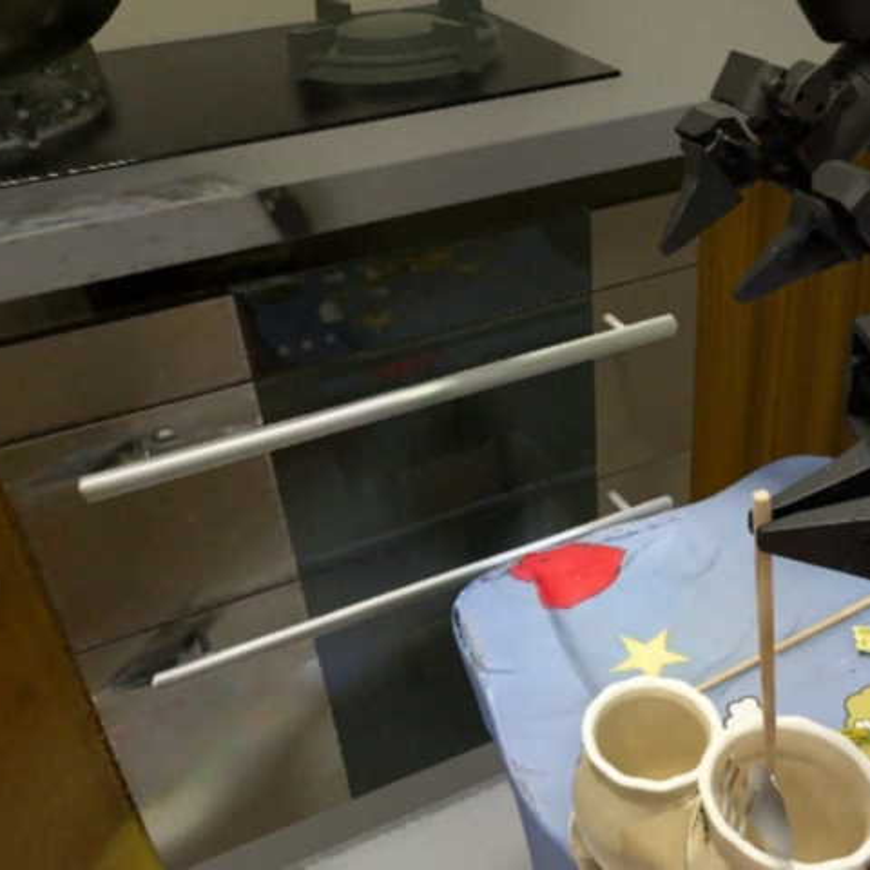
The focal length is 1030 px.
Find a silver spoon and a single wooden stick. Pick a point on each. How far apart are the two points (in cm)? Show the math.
Silver spoon: pixel (767, 802), depth ~ 43.2 cm
Single wooden stick: pixel (798, 638), depth ~ 76.6 cm
Difference in the image plane ~ 9.3 cm
Depth difference = 76.6 - 43.2 = 33.4 cm
Total distance = sqrt(difference in the image plane**2 + depth difference**2) = sqrt(9.3**2 + 33.4**2) = 34.7 cm
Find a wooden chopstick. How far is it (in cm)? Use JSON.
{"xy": [765, 586], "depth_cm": 41.8}
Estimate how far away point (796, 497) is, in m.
0.40
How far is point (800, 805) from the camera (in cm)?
54.9
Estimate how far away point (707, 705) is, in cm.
56.6
